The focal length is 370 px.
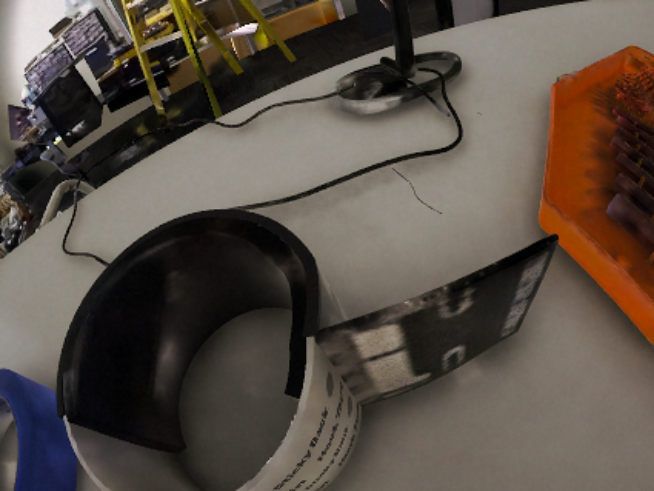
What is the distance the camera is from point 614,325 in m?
0.103

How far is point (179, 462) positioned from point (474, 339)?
0.381 ft

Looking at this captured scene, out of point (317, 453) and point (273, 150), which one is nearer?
point (317, 453)

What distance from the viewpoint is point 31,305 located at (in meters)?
0.208

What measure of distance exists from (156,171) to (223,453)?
20.9 cm

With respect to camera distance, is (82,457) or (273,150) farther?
(273,150)

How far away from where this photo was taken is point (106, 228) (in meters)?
0.228

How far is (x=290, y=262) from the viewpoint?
0.088m

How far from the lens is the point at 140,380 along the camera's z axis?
0.380ft

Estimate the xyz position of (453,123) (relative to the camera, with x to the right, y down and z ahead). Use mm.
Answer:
(71, -68, 190)

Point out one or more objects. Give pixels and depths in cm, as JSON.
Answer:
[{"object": "blue tape roll", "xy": [36, 420], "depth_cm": 11.6}, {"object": "black-white tape roll", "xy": [136, 297], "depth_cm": 11.3}, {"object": "thin dark panel", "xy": [423, 322], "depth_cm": 8.1}, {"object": "black stand", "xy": [380, 86], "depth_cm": 20.4}]

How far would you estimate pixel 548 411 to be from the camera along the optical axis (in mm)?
96

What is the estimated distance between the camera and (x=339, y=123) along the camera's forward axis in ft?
0.712

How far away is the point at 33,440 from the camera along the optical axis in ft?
0.353

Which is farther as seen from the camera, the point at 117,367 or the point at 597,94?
the point at 597,94

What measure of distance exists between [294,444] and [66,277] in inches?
8.99

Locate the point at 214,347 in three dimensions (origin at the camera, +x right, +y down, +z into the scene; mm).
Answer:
(-48, 43, 147)

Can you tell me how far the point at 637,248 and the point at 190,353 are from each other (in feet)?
0.634
